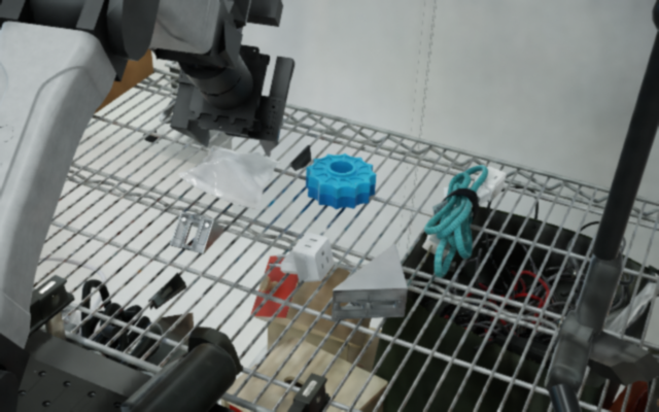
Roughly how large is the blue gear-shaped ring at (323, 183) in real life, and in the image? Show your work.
True span ~ 8.3 cm
Edge pixels: (306, 181), (375, 181)
Apparent span = 375 - 306 = 69 px
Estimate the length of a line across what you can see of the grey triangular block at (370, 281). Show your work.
True span ~ 6.4 cm
Edge pixels: (341, 282), (405, 280)
Apparent span = sqrt((405 - 341)**2 + (282 - 280)**2) = 64 px
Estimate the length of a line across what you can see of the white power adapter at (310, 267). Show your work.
True span ~ 4.5 cm
Edge pixels: (294, 246), (320, 281)
Apparent span = sqrt((320 - 294)**2 + (281 - 246)**2) = 44 px
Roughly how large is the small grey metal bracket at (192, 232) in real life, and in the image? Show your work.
True span ~ 4.6 cm
Edge pixels: (176, 227), (216, 240)
Apparent span = sqrt((216 - 176)**2 + (240 - 227)**2) = 42 px
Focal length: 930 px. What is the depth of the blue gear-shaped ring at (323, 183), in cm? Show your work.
Depth = focal length * true span / apparent span = 930 * 8.3 / 69 = 111.9 cm
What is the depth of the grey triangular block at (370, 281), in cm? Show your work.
Depth = focal length * true span / apparent span = 930 * 6.4 / 64 = 93.0 cm
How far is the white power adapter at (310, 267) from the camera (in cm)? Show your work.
Depth = focal length * true span / apparent span = 930 * 4.5 / 44 = 95.1 cm
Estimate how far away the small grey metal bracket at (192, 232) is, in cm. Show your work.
Depth = focal length * true span / apparent span = 930 * 4.6 / 42 = 101.9 cm
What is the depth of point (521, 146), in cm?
187.9
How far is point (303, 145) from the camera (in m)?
2.093
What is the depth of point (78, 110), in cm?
59.5
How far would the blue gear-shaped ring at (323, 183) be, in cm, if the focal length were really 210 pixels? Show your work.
Depth = focal length * true span / apparent span = 210 * 8.3 / 69 = 25.3 cm
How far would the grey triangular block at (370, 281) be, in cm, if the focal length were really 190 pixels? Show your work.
Depth = focal length * true span / apparent span = 190 * 6.4 / 64 = 19.0 cm
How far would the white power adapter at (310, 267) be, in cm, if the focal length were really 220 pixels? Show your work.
Depth = focal length * true span / apparent span = 220 * 4.5 / 44 = 22.5 cm
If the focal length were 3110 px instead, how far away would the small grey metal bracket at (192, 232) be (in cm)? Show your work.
Depth = focal length * true span / apparent span = 3110 * 4.6 / 42 = 340.6 cm
